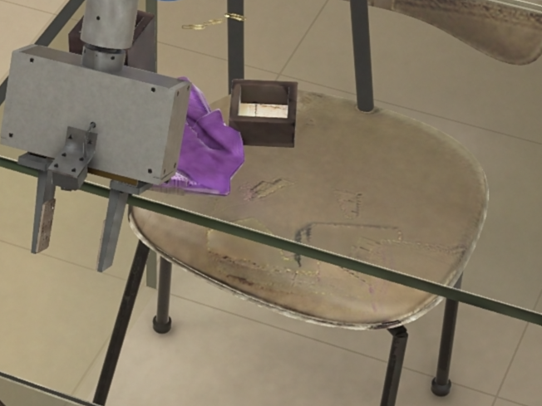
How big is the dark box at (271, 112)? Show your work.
True size ~ 7.6 cm
Edges: (229, 111), (295, 114)
Apparent size = sqrt((295 - 229)**2 + (114 - 111)**2) = 66 px
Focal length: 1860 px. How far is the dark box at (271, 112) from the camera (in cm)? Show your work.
Depth = focal length * true size / apparent size = 1860 * 7.6 / 66 = 214.2 cm
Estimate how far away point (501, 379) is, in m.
2.88
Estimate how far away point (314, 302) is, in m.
2.38
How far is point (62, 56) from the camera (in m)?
1.58
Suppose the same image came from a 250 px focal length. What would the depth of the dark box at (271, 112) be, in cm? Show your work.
Depth = focal length * true size / apparent size = 250 * 7.6 / 66 = 28.8 cm
